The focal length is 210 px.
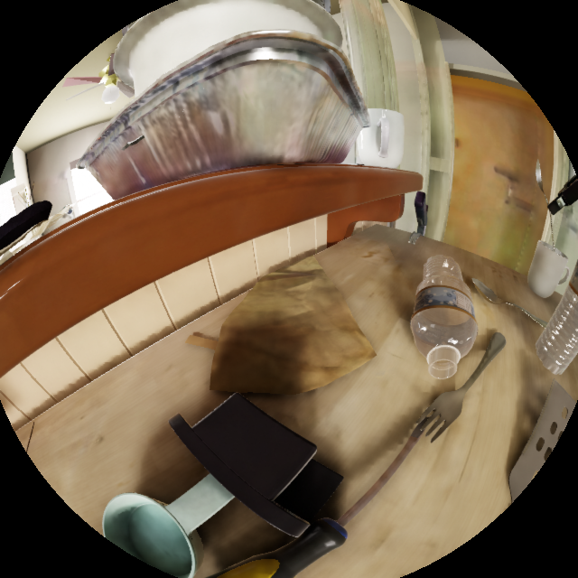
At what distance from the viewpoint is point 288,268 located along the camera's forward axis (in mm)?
332

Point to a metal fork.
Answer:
[447,414]

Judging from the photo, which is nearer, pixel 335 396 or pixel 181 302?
pixel 335 396

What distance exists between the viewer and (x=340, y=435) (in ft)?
0.408

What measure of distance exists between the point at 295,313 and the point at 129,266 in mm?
186

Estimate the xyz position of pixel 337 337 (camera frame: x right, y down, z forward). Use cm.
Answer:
(4.8, 4.8, 20.5)

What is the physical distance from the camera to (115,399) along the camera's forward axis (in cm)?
14.1

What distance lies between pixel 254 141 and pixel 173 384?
0.668 ft

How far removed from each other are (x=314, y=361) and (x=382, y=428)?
8.4 centimetres

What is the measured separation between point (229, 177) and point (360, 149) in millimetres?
296

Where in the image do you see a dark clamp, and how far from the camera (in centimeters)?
(420, 200), 36.7 centimeters

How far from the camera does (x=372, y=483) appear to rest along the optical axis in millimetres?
90

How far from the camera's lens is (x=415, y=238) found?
1.411 ft

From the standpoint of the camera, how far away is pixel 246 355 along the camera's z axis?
190 mm

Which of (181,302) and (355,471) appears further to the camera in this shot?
(181,302)

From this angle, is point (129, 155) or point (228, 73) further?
point (129, 155)

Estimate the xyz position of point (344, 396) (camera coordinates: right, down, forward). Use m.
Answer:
(0.045, 0.086, 0.153)

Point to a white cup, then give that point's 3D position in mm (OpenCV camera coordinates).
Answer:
[530,282], at (487, -14, 228)

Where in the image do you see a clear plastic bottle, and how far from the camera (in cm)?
(452,313), 15.0 cm

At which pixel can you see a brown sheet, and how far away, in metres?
[291, 302], 0.254 metres

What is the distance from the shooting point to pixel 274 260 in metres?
0.388

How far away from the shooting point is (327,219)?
1.522 feet

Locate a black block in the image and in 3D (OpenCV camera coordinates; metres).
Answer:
[237, 456], at (-0.025, 0.082, 0.080)
